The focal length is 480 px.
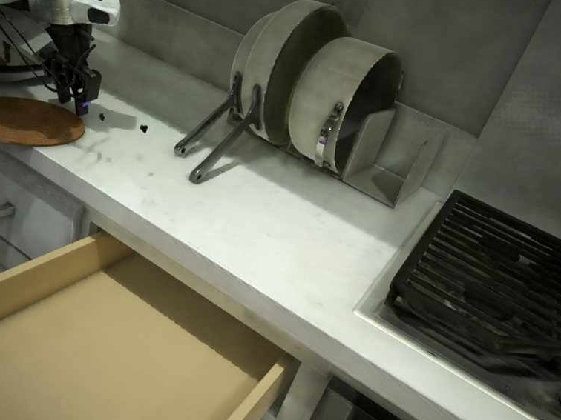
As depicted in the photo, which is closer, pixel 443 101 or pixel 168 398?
pixel 168 398

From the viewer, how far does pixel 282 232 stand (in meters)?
0.75

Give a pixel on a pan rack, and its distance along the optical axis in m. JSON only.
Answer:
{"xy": [378, 181], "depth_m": 1.052}

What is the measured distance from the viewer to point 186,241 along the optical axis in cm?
65.1

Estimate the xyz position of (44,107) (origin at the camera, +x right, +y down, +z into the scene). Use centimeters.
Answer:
(-42.6, -18.6, 86.3)

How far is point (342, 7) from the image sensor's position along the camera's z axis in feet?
3.62

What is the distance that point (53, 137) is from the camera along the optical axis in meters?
0.78

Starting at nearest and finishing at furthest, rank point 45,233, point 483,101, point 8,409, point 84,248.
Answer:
point 8,409 < point 84,248 < point 45,233 < point 483,101

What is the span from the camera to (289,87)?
1.09m

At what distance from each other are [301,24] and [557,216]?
0.67 m

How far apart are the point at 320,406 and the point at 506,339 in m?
0.25

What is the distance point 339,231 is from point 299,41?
460 millimetres

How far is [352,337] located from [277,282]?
121 millimetres

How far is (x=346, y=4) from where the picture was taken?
1096mm

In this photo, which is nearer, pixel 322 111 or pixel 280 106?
pixel 322 111

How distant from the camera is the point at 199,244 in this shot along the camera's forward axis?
65.3 centimetres

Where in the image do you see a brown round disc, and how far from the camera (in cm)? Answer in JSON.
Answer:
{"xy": [28, 126], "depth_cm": 78.3}

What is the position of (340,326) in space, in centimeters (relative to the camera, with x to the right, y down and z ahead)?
(7.5, 14.5, 59.5)

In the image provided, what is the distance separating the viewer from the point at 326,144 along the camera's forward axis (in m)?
0.90
